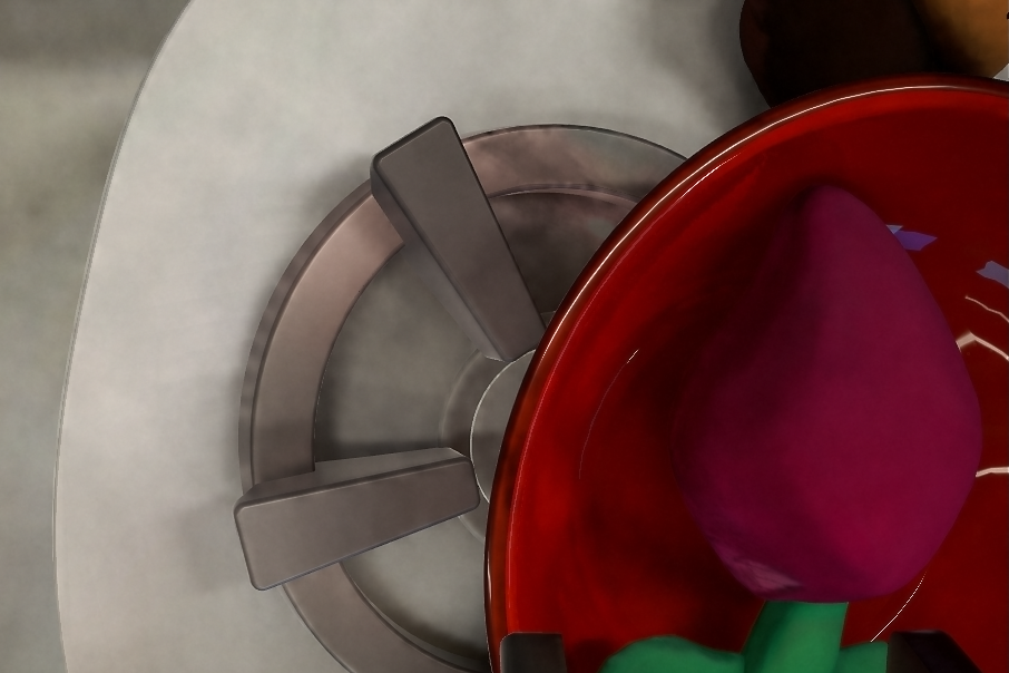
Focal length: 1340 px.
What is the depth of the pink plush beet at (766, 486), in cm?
24.5
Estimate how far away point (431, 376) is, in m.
0.27
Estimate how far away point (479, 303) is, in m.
0.26
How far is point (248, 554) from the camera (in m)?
0.25
